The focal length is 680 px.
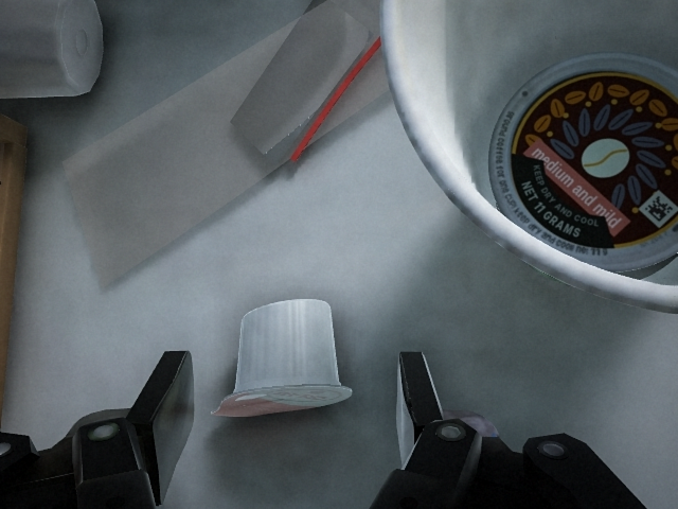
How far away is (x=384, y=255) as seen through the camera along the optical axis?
0.210 metres

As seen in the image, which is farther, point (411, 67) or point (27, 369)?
point (27, 369)

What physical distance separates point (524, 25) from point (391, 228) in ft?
0.248

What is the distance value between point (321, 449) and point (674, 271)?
11.0 centimetres

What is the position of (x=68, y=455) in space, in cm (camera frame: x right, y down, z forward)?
(-5.4, 4.0, 13.5)

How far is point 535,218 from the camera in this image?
150 millimetres

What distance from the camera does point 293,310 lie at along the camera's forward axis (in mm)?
187

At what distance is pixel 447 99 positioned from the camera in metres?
0.130

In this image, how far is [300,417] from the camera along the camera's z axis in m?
0.207

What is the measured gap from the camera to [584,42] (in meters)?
0.173

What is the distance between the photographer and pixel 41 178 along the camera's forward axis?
9.57 inches

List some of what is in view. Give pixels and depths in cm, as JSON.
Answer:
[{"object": "creamer cup", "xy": [280, 353], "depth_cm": 18.2}, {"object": "small plastic bag", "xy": [232, 115], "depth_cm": 22.5}]

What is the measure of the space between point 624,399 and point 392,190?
90 millimetres

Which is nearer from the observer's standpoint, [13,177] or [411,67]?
[411,67]

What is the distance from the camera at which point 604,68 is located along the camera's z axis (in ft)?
0.499

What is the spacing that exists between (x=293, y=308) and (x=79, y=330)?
0.087m

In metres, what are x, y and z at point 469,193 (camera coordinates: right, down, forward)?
(0.018, -0.008, 0.091)

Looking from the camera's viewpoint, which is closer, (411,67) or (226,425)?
(411,67)
